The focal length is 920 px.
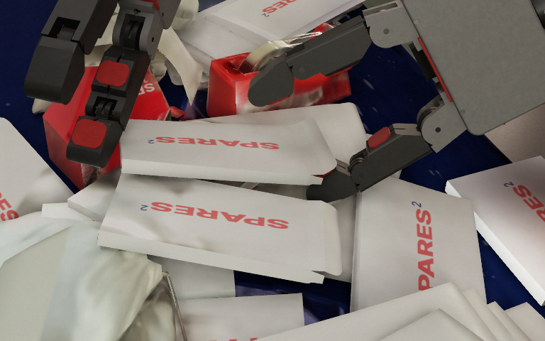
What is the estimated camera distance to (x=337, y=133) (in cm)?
111.6

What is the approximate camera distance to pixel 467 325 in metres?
0.774

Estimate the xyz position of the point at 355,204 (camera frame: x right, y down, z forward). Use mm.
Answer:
(95, 38, 1049)

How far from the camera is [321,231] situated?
2.999 feet

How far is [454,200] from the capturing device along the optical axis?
105.7cm

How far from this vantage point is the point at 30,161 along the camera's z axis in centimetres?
107.0

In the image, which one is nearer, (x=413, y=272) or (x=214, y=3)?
(x=413, y=272)

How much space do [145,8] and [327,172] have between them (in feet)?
0.870

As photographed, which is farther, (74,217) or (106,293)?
(74,217)

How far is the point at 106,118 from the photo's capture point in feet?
3.198

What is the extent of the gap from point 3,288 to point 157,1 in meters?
0.353

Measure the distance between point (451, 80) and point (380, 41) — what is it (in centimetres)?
8.5

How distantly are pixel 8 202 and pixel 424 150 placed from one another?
45.9 cm

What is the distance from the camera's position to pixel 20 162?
107.0cm

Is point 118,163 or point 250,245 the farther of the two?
point 118,163

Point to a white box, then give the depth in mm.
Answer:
(278, 241), 888 mm

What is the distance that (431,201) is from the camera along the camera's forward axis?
3.422ft

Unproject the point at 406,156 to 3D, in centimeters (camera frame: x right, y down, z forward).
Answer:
(14.4, -1.5, 98.6)
